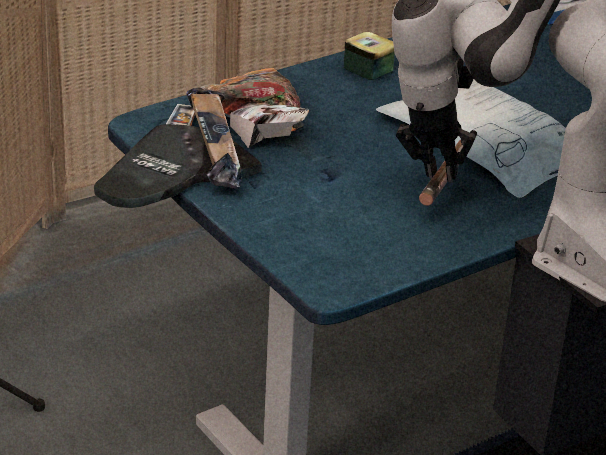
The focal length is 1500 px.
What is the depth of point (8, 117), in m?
3.468
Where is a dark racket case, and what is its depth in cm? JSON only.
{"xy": [156, 164], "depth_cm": 255.7}
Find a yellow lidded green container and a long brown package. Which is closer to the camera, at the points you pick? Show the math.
Yellow lidded green container: pixel (356, 61), depth ~ 286.7 cm
Long brown package: pixel (215, 133), depth ~ 258.6 cm
Comparison: 258.6 < 286.7
Closer: long brown package
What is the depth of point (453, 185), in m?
2.553
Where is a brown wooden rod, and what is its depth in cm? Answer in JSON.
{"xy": [429, 189], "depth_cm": 241.8}
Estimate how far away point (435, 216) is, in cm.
247.2
